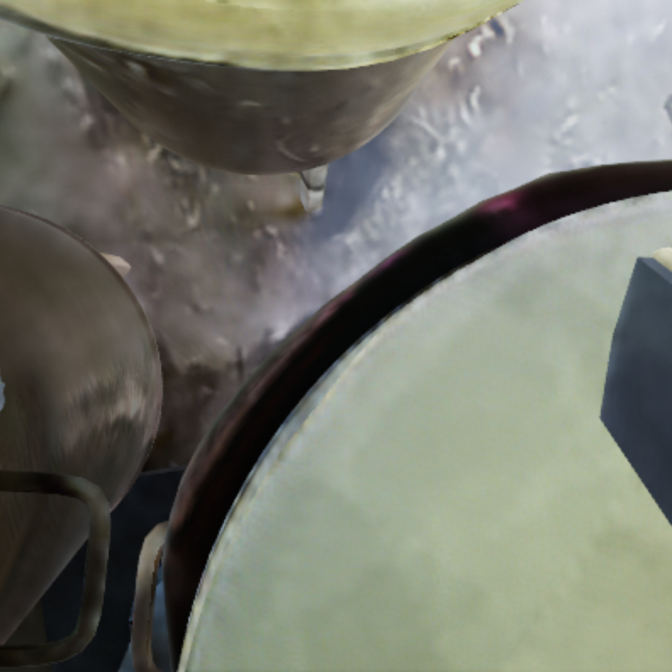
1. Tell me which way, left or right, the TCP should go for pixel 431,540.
Right, no doubt.
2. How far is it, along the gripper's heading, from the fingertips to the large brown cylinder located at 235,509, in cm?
10.1 cm or so.
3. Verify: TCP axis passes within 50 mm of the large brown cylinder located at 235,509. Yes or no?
no
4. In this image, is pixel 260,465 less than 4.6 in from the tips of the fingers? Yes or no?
no
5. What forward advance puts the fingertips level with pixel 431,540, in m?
Pixel 431,540: 0.090 m.
